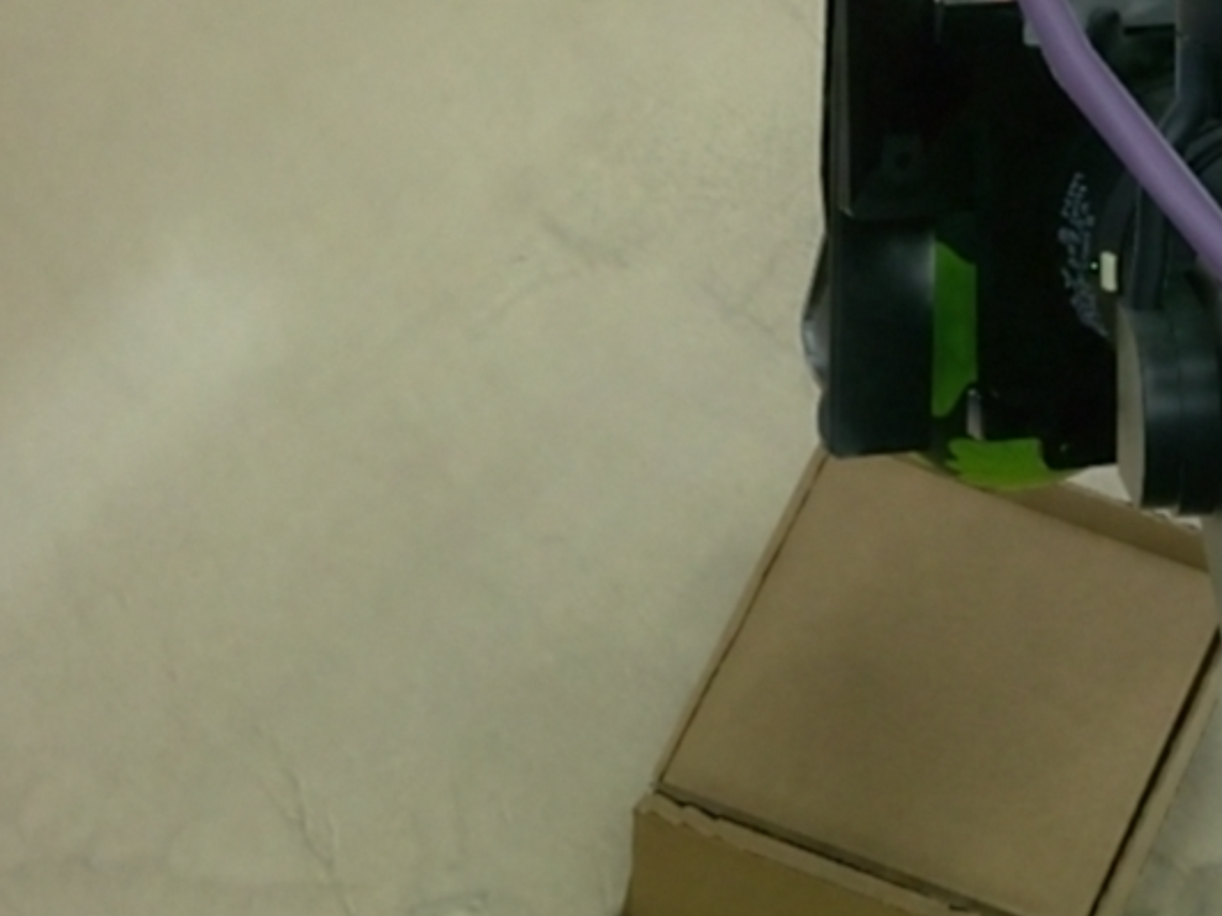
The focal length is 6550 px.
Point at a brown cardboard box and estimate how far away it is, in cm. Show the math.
Pixel: (887, 815)
Edges: (718, 642), (1154, 838)
Apparent span = √((1154 - 718)² + (838 - 642)²) = 478 px
Physical span ≈ 10.7 cm
Depth = focal length · physical span / apparent span = 6550 · 10.7 / 478 = 146.6 cm
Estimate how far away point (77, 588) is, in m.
1.53
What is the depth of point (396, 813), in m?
1.50
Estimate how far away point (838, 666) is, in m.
1.46
